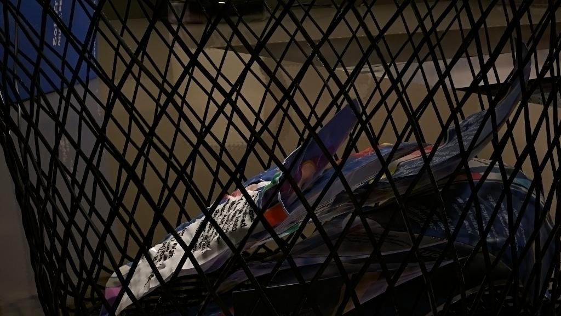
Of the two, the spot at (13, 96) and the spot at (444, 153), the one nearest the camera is the spot at (444, 153).
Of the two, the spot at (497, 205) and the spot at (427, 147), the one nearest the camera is the spot at (497, 205).
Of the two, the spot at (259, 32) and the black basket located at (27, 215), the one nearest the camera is the black basket located at (27, 215).
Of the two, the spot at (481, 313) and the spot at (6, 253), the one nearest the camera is the spot at (481, 313).
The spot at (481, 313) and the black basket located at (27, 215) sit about 13.3 cm from each other.
